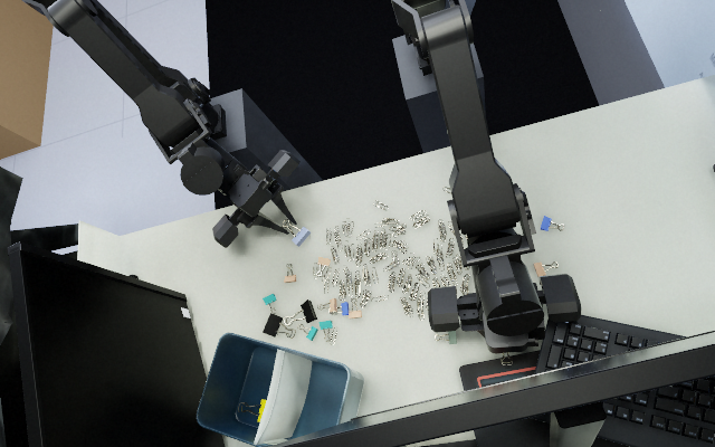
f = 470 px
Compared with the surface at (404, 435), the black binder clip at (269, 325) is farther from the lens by 47.8 cm.
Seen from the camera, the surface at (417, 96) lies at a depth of 84.1 cm.
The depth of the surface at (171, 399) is 65.9 cm.
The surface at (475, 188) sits 47.9 cm from the camera.
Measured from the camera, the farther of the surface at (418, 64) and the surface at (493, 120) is the surface at (493, 120).
